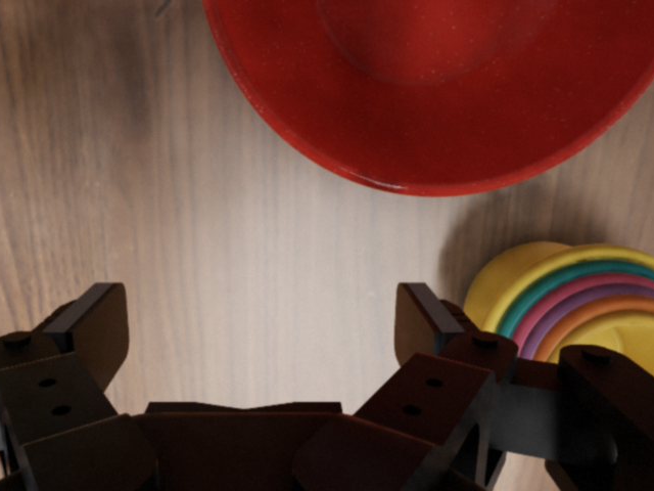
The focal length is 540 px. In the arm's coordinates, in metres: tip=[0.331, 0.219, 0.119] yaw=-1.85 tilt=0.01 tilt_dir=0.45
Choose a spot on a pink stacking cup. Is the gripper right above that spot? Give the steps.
Pink stacking cup: pixel (605, 278)
Spot straight below the gripper: (271, 236)
Error right in the picture ~ 0.118 m
Error up in the picture ~ -0.003 m
Picture right, in the arm's axes = (cos(yaw), sin(yaw)) = (cos(-1.85), sin(-1.85)) = (-0.276, -0.961)
Picture up, in the arm's axes = (-sin(yaw), cos(yaw)) = (0.961, -0.276)
Move = error right * picture right + error up * picture up = 0.118 * (-0.276, -0.961) + (-0.003) * (0.961, -0.276) = (-0.035, -0.113) m
Target = tip + move = (0.331, 0.219) + (-0.035, -0.113) = (0.296, 0.106) m
Distance to move = sqrt((-0.035)**2 + (-0.113)**2) = 0.118 m
Lined up (within 0.02 m)? 0.118 >= 0.02, so no
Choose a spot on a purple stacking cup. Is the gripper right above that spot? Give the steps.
Purple stacking cup: pixel (533, 333)
Spot straight below the gripper: (271, 236)
Error right in the picture ~ 0.094 m
Error up in the picture ~ -0.022 m
Picture right, in the arm's axes = (cos(yaw), sin(yaw)) = (cos(-1.85), sin(-1.85)) = (-0.276, -0.961)
Picture up, in the arm's axes = (-sin(yaw), cos(yaw)) = (0.961, -0.276)
Move = error right * picture right + error up * picture up = 0.094 * (-0.276, -0.961) + (-0.022) * (0.961, -0.276) = (-0.047, -0.084) m
Target = tip + move = (0.331, 0.219) + (-0.047, -0.084) = (0.284, 0.135) m
Distance to move = sqrt((-0.047)**2 + (-0.084)**2) = 0.096 m
Lined up (within 0.02 m)? 0.096 >= 0.02, so no
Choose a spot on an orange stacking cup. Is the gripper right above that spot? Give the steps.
Orange stacking cup: pixel (566, 327)
Spot straight below the gripper: (271, 236)
Error right in the picture ~ 0.102 m
Error up in the picture ~ -0.017 m
Picture right, in the arm's axes = (cos(yaw), sin(yaw)) = (cos(-1.85), sin(-1.85)) = (-0.276, -0.961)
Picture up, in the arm's axes = (-sin(yaw), cos(yaw)) = (0.961, -0.276)
Move = error right * picture right + error up * picture up = 0.102 * (-0.276, -0.961) + (-0.017) * (0.961, -0.276) = (-0.044, -0.093) m
Target = tip + move = (0.331, 0.219) + (-0.044, -0.093) = (0.287, 0.126) m
Distance to move = sqrt((-0.044)**2 + (-0.093)**2) = 0.103 m
Lined up (within 0.02 m)? 0.103 >= 0.02, so no
